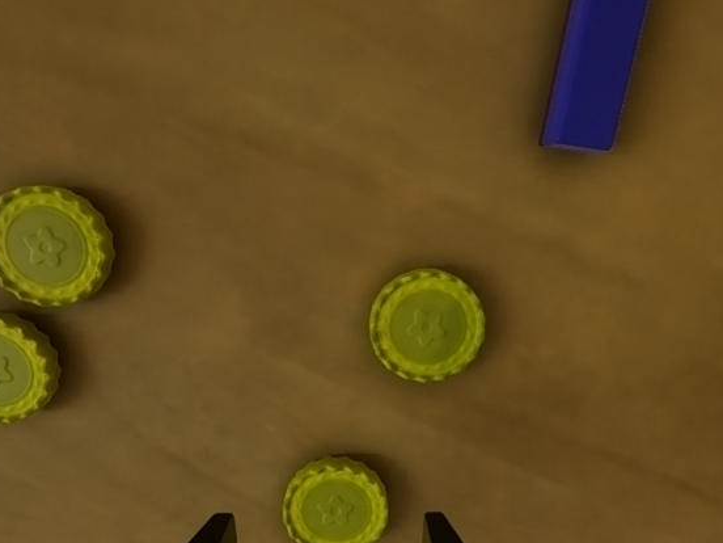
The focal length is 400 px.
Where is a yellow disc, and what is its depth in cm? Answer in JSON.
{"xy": [326, 512], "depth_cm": 12.3}
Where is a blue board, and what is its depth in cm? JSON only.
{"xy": [603, 16], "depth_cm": 9.1}
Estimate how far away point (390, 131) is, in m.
0.107
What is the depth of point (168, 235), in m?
0.111
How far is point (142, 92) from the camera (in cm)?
10.4
